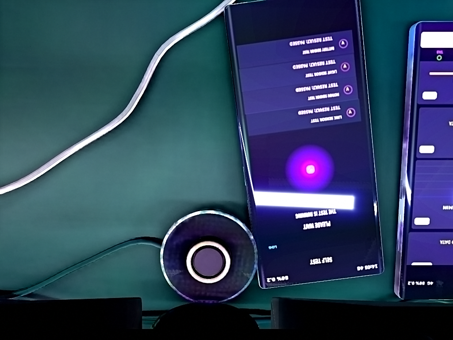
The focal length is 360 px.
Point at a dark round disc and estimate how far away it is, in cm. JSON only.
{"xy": [218, 277], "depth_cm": 19.7}
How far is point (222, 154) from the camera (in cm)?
21.1
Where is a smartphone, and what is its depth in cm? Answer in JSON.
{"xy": [298, 243], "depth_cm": 20.7}
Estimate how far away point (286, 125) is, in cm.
20.0
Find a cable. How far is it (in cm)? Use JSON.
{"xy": [97, 256], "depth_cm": 21.6}
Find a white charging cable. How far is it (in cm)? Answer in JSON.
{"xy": [58, 158], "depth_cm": 20.8}
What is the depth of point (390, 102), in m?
0.208
